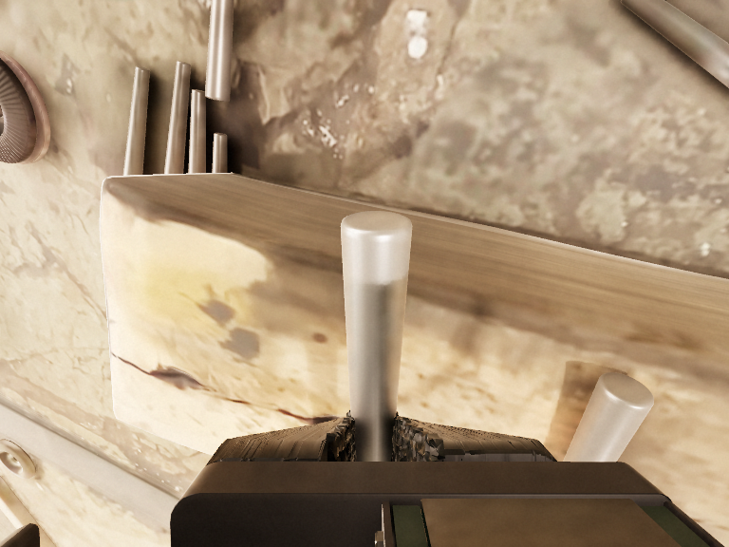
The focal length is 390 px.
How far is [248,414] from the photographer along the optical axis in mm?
239

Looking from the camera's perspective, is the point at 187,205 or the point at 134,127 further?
the point at 134,127

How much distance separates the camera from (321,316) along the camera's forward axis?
0.193m

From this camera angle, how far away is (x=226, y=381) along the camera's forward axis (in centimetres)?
23.4

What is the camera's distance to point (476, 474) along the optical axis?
58 millimetres

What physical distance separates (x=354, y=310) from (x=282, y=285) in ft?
0.328

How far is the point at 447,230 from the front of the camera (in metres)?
0.262

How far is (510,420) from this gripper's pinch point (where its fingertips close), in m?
0.077

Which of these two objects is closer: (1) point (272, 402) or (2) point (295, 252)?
(2) point (295, 252)

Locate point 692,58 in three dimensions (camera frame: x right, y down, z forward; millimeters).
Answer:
(182, -119, 215)

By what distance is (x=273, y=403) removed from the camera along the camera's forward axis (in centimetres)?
22.9

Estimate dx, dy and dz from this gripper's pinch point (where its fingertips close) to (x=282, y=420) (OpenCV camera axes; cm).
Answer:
(-5.3, 3.0, 9.4)

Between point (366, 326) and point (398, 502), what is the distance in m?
0.053

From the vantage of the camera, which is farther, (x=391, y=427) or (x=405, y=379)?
(x=405, y=379)

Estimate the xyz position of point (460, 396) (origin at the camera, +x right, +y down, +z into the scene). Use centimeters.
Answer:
(4.6, 5.8, 18.3)

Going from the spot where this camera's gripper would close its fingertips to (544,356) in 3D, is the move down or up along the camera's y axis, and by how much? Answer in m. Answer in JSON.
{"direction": "up", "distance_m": 0.023}

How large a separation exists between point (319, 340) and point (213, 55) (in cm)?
23.2

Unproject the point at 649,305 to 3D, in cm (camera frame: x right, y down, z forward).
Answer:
(13.7, 1.5, 18.6)

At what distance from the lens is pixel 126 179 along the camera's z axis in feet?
0.781

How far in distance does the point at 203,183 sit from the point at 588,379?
25.7 cm

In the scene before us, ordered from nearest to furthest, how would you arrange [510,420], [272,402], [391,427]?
[391,427], [510,420], [272,402]

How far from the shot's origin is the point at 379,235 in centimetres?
9.1

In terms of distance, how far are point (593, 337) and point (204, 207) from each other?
0.205m

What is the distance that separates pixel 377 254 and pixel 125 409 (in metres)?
0.279

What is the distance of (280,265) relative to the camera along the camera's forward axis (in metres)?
0.193

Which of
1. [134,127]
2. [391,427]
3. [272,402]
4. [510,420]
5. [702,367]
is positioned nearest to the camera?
[391,427]

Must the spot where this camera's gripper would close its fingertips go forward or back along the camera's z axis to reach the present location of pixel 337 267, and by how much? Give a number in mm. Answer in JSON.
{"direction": "forward", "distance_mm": 45}
